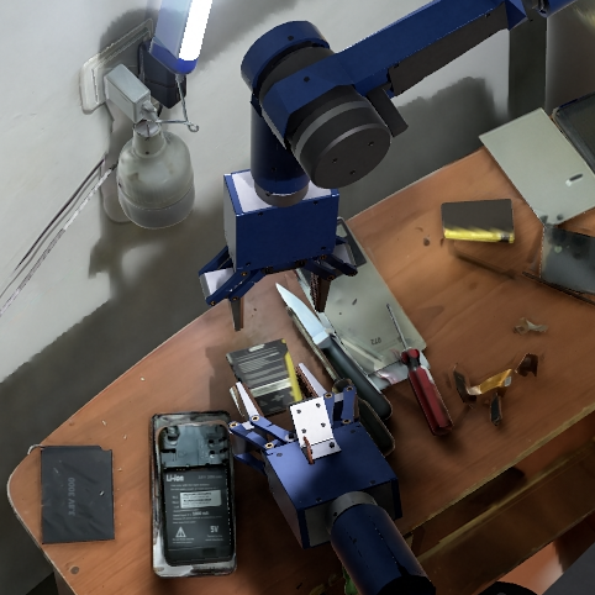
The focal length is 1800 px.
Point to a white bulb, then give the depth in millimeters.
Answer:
(162, 163), 1654 millimeters

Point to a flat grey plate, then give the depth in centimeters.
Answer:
(546, 158), 170.6 centimeters

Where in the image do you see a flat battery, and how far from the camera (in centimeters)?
[88, 498], 150.8 centimeters

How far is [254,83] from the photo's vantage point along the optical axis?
1.234 metres

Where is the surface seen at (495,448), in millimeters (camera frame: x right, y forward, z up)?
(170, 1547, -130)

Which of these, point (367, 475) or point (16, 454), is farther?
point (16, 454)

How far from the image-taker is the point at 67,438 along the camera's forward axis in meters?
1.540

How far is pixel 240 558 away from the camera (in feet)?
4.877

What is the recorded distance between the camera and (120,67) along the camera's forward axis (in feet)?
5.310

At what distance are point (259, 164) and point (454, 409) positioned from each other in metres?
0.353

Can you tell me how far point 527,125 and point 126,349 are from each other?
0.560 m

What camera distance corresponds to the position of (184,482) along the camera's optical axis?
1509mm

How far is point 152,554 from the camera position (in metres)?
1.486

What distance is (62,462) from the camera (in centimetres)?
152.5

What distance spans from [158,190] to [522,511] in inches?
19.94

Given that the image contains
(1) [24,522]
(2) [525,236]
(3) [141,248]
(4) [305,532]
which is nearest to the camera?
(4) [305,532]

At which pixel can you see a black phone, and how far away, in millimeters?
(204,507), 1497 millimeters

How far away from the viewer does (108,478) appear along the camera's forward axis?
151.8cm

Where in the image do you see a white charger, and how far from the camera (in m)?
(131, 93), 1.604 m

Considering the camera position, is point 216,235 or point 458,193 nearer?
point 458,193

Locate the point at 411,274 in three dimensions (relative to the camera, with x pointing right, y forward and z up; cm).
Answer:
(10.4, 163.8, 2.1)

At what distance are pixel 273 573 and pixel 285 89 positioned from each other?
45.9cm
